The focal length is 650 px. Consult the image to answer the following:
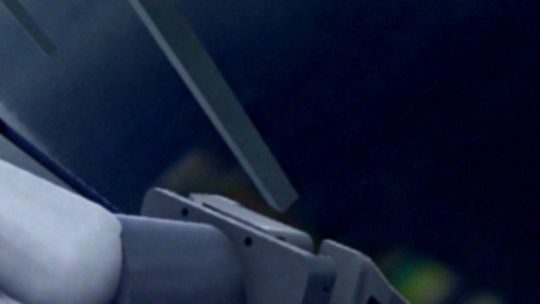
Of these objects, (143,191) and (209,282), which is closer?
(209,282)

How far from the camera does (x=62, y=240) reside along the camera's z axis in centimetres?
18.3

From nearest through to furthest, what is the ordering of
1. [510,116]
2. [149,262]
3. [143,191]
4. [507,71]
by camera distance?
[149,262] < [510,116] < [507,71] < [143,191]

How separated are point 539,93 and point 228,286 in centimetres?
104.5

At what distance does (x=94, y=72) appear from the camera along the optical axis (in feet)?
6.778

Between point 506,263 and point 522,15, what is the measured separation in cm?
58.9

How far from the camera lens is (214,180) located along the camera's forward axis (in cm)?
137.7

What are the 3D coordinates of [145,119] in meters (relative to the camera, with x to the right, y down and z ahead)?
(-0.327, -0.084, 1.705)

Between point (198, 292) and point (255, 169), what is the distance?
36.96 inches

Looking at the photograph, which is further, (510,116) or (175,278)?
(510,116)

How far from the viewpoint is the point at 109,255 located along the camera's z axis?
0.189 m

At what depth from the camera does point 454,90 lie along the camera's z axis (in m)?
1.236

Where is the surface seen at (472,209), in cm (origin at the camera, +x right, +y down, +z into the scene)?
(31.6, 9.0, 101.9)

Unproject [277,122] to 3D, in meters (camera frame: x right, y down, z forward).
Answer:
(0.016, -0.064, 1.425)

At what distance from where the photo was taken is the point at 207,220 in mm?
239

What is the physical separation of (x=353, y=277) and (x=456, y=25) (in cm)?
124.9

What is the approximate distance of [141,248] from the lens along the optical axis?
19.7 cm

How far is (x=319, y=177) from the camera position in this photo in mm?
1233

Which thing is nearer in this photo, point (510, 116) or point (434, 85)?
point (510, 116)

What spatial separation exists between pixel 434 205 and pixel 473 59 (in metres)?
0.362

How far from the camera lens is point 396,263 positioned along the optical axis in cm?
100.9

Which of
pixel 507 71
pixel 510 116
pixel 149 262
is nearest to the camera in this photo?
pixel 149 262

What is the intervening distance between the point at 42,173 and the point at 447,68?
1.090 metres
